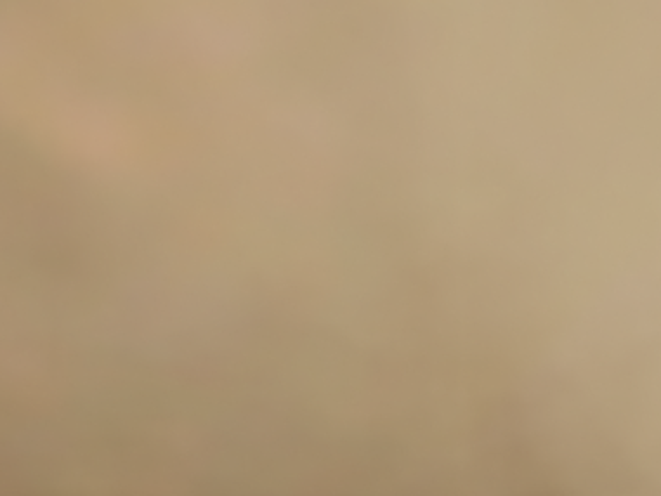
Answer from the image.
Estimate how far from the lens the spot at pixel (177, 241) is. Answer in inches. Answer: 4.4 in
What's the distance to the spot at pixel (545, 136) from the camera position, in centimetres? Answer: 10.9 cm
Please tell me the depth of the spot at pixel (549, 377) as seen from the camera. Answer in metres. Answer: 0.117 m
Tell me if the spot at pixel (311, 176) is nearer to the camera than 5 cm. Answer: no
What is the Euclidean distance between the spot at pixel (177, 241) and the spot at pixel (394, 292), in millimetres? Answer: 13 mm
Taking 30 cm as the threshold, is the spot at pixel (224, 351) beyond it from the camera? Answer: no
